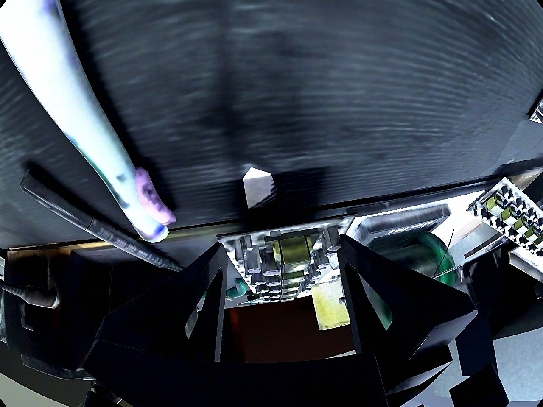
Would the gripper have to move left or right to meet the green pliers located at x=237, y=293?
Left
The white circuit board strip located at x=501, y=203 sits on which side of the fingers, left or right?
Right
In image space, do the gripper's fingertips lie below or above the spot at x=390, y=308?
Above
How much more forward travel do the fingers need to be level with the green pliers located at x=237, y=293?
3.9 inches
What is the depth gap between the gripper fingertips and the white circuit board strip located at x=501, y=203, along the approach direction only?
1.7 inches
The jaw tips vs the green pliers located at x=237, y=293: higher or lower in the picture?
Higher
